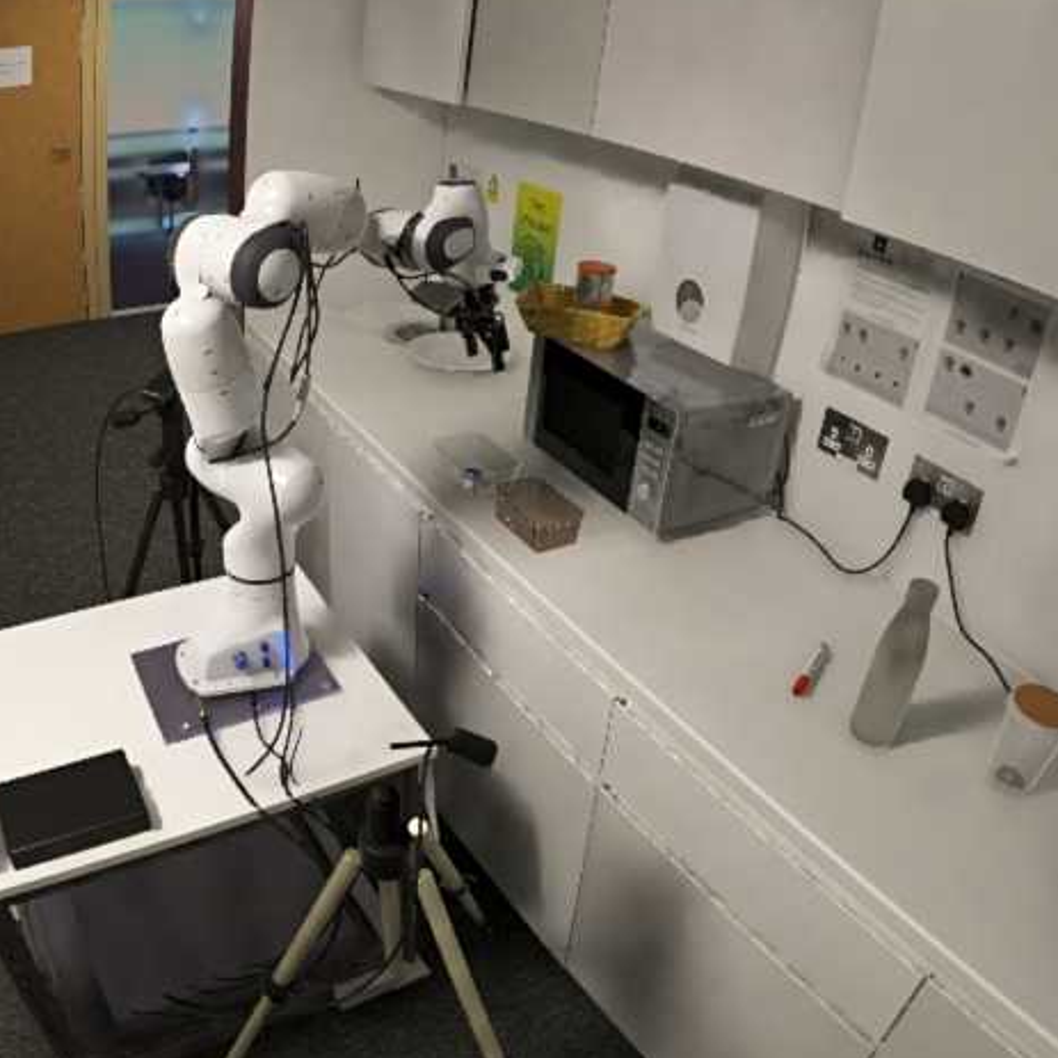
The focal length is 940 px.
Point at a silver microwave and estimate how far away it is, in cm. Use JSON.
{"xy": [581, 405], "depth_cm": 172.5}
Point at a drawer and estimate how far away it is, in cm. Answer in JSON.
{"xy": [739, 995], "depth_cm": 127.1}
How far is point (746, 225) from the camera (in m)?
1.549
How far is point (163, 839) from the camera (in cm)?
113.2
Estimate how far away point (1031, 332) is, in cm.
130.2
